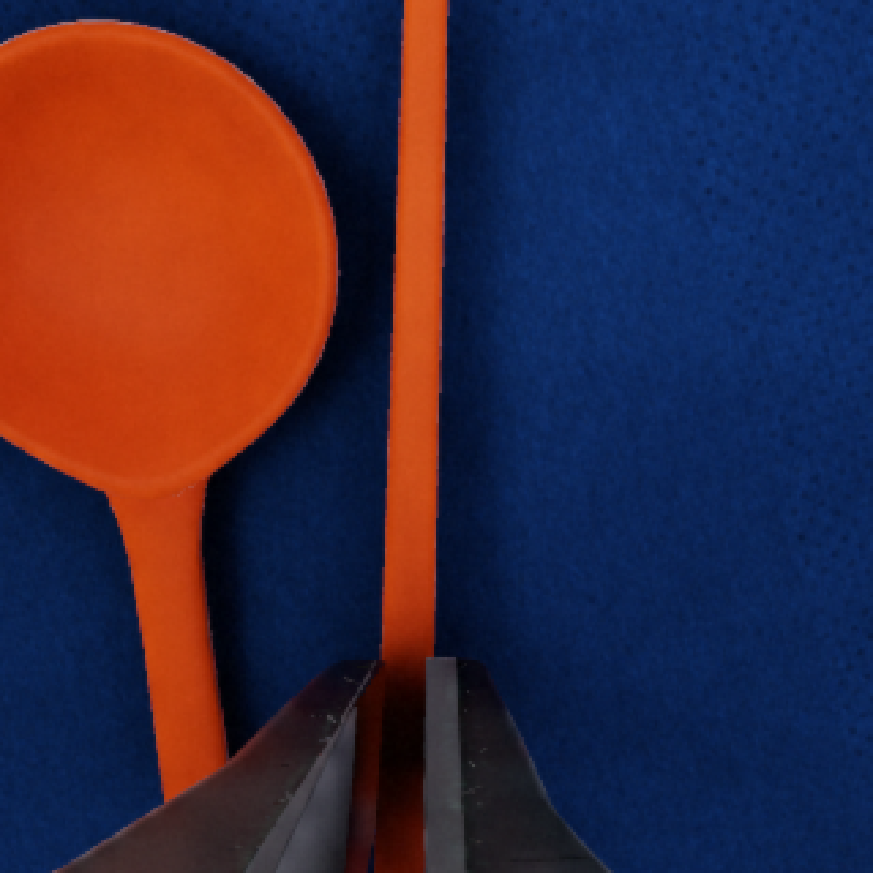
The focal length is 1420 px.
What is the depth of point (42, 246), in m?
0.143
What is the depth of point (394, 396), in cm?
13.6
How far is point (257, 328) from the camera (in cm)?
14.2
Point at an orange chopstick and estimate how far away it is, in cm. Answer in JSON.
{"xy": [424, 285], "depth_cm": 13.4}
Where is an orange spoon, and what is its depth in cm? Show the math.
Pixel: (99, 208)
Opposite edges: (28, 452), (337, 287)
Size in pixels = √((337 - 28)² + (452 - 287)²) = 350 px
Real size ≈ 3.5 cm
Distance = focal length × real size / size in pixels = 1420 × 3.5 / 350 = 14.2 cm
